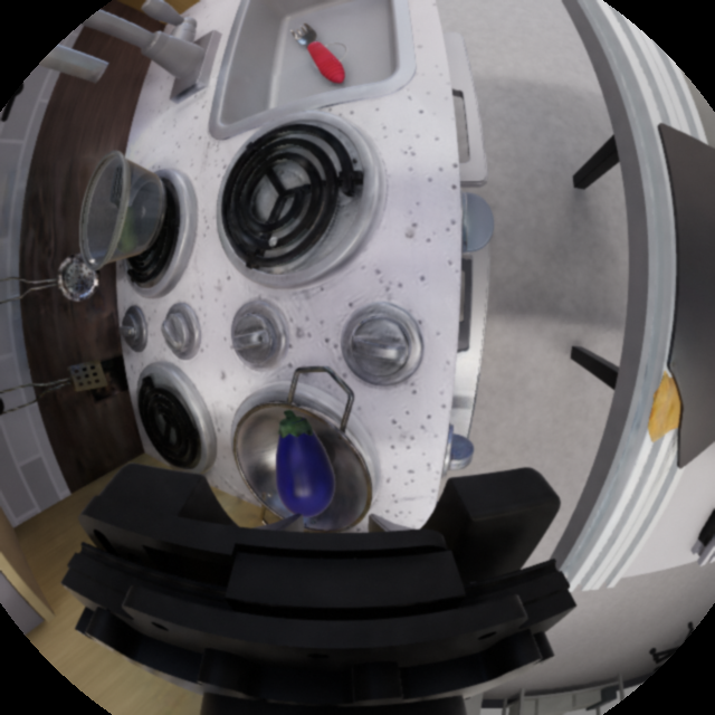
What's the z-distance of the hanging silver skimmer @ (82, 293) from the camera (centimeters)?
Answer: 19.7
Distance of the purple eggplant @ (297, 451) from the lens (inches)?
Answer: 6.5
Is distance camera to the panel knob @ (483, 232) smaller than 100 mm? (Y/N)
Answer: N
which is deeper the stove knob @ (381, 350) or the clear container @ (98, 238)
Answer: clear container
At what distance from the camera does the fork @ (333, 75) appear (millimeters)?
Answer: 199
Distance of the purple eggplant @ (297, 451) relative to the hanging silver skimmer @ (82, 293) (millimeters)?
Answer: 262
